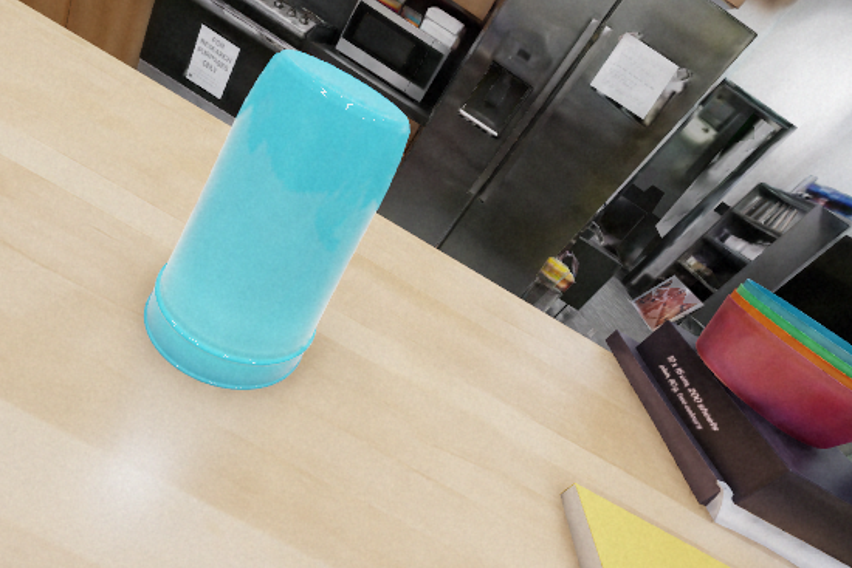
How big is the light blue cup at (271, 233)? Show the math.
True span ≈ 12.7 cm
Endpoints: (198, 380), (351, 76)
Span in pixels = sqrt((351 - 198)^2 + (380 - 76)^2) = 340 px
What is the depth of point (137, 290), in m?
0.19
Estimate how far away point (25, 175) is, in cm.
21.3
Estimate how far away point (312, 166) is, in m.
0.14
